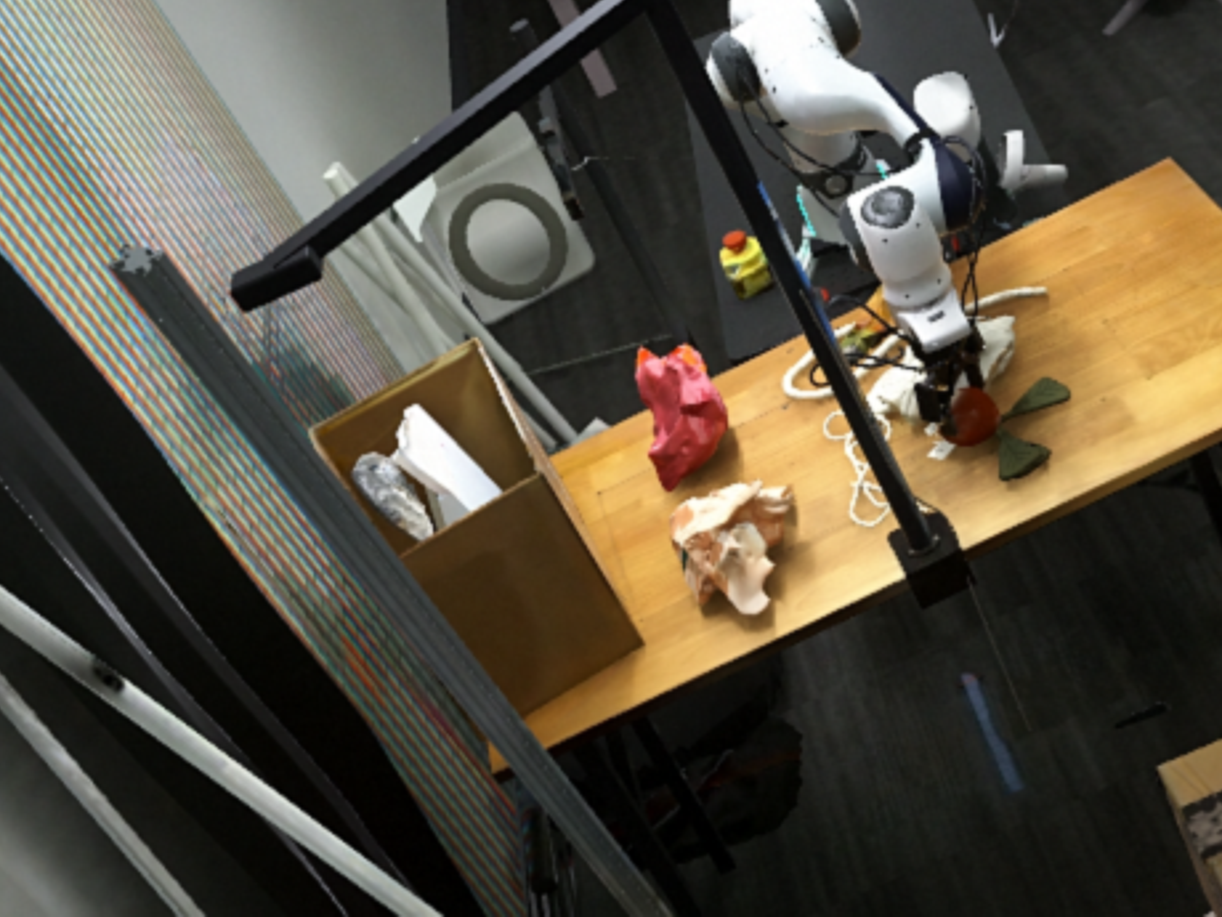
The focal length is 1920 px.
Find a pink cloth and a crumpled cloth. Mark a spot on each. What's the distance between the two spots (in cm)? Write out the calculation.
Pink cloth: at (670, 400), depth ≈ 271.2 cm
Crumpled cloth: at (742, 532), depth ≈ 245.3 cm
Difference in the image plane ≈ 19.1 cm
Depth difference = 271.2 − 245.3 = 25.9 cm
Distance = √(difference in the image plane² + depth difference²) = √(19.1² + 25.9²) = 32.2 cm
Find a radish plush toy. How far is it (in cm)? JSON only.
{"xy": [1018, 461], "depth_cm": 244.7}
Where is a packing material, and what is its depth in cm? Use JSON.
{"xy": [468, 482], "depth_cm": 258.1}
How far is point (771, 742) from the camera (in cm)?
348.4
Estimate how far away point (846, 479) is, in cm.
259.6
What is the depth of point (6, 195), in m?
2.50
